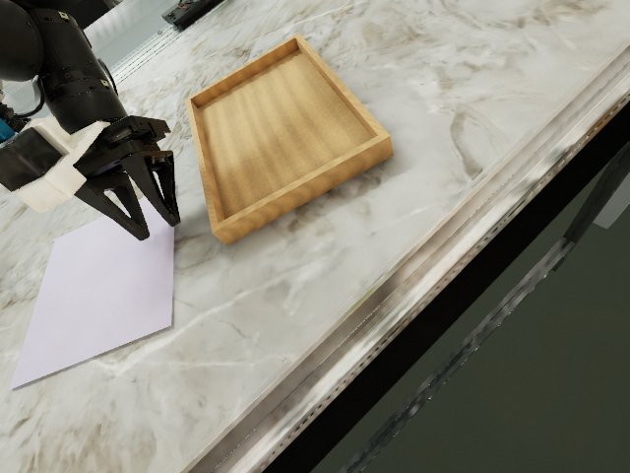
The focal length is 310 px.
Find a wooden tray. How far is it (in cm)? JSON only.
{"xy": [373, 153], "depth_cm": 29.5}
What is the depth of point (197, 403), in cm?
24.6
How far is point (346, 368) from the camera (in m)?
0.235
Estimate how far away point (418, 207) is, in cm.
26.8
